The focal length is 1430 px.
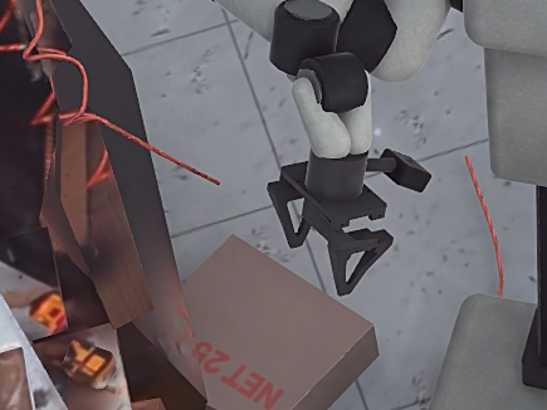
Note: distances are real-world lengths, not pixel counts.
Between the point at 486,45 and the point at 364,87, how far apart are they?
1.151ft

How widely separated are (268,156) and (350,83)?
188.3cm

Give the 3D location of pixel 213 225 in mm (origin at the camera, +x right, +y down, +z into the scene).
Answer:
(-132, 46, 3146)

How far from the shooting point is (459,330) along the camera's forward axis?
8.726ft

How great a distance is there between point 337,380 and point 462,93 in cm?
82.7

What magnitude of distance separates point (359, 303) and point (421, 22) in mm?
1366

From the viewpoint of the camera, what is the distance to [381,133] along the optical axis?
3.233m

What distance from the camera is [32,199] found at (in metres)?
2.178

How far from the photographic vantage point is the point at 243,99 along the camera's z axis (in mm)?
3357

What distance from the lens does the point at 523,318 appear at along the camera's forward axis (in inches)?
104.15

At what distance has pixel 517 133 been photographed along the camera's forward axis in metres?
1.823

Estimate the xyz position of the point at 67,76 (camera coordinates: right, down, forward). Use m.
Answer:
(-0.391, -0.244, 2.746)

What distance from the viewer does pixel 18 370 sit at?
204.9 cm

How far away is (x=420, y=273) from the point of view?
2.986 m

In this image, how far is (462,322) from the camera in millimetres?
2669

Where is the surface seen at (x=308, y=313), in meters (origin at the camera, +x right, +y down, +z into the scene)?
(0.070, 0.215, 2.823)
